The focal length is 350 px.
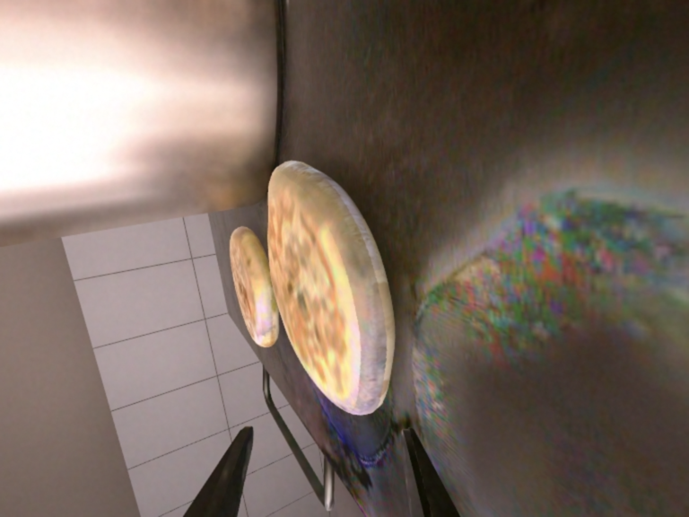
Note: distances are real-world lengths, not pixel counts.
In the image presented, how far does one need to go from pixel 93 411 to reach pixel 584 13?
1.95 metres

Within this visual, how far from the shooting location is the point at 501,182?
9.1 centimetres

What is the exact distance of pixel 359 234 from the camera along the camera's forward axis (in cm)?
13.5

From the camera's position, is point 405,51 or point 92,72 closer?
point 405,51

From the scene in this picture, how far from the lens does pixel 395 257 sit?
0.14 meters

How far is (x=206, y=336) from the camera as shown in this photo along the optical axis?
5.473 feet

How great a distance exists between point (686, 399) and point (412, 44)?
0.366 feet

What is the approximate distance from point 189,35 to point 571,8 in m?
0.17

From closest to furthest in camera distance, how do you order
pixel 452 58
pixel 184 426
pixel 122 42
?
pixel 452 58, pixel 122 42, pixel 184 426

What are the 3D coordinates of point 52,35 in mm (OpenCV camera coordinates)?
(-125, -95, 149)

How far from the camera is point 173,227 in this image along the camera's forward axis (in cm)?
155.2

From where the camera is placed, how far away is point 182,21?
0.553 ft

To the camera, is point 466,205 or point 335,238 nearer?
point 466,205

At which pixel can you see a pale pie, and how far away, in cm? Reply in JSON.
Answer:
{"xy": [336, 292], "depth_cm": 13.9}

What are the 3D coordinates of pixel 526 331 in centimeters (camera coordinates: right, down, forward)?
(4.9, 2.0, 9.3)

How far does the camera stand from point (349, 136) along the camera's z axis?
15.3cm

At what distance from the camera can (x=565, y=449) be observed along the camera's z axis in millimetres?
90

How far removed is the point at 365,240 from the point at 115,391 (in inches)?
71.16
